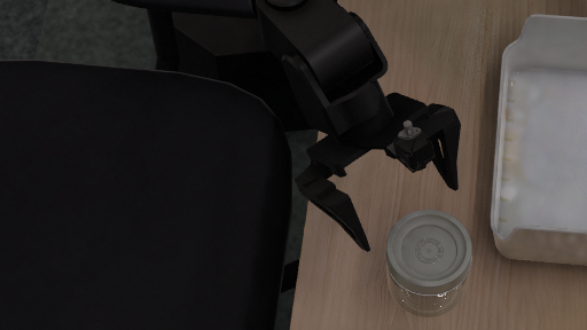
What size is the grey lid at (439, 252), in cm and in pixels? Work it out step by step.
Actual span ≈ 7.8 cm
Endpoints: (386, 252), (472, 252)
Span in pixels = 472 - 386 = 86 px
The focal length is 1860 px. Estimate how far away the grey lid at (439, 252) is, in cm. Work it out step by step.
Distance = focal length × actual span / span in pixels = 1860 × 7.8 / 86 = 168.7 cm
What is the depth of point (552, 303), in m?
1.77
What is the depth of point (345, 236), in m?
1.81
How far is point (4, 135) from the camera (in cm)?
206.0
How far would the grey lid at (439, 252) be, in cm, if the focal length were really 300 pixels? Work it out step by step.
Distance = focal length × actual span / span in pixels = 300 × 7.8 / 86 = 27.2 cm
